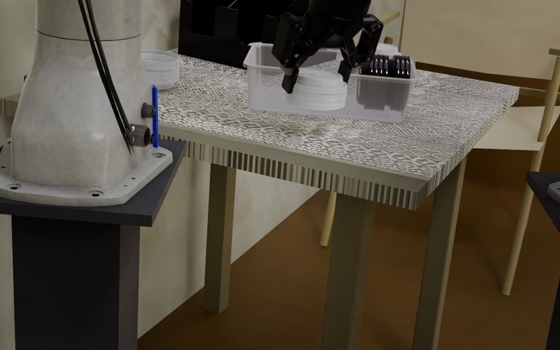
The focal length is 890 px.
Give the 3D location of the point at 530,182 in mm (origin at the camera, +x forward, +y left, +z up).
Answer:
(1042, -294, -9)

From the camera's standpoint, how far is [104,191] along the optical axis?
2.850ft

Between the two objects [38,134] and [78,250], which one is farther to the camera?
[78,250]

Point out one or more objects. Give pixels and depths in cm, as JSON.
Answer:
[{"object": "white lids", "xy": [323, 87], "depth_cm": 112.9}]

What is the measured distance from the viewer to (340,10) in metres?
1.071

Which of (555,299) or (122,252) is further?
(555,299)

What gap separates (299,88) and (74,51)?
329mm

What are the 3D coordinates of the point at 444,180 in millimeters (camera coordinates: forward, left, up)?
(1544, -287, -10)

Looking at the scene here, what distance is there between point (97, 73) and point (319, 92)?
1.068ft

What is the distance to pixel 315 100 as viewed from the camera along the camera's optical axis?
3.702ft

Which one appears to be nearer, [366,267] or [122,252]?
[122,252]

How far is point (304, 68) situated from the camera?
46.52 inches

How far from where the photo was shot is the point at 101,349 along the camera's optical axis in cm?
96.7

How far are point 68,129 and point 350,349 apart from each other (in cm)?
48.2

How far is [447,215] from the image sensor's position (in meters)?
1.560

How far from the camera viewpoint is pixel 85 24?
0.796 m

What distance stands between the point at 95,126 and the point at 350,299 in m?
0.413

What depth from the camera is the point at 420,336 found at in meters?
1.649
